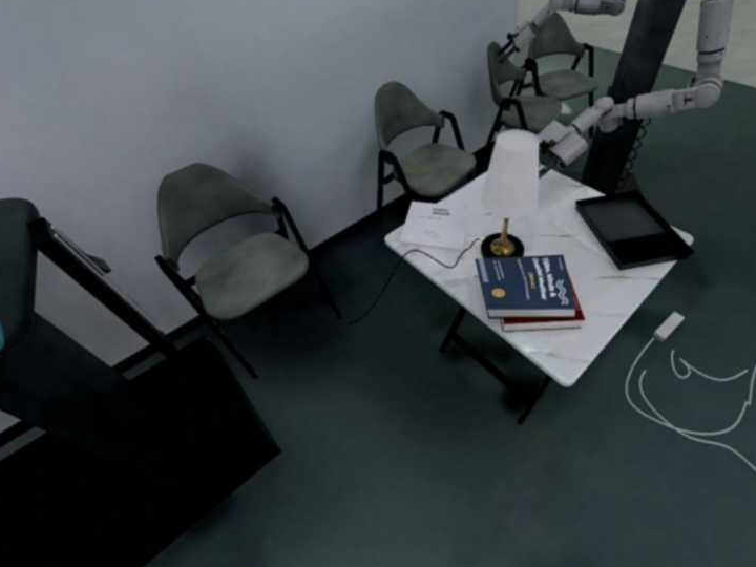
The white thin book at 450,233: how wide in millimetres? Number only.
209
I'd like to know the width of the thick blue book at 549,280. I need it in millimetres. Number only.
231
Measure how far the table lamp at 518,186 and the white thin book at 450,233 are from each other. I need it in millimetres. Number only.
362
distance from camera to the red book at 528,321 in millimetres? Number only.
968
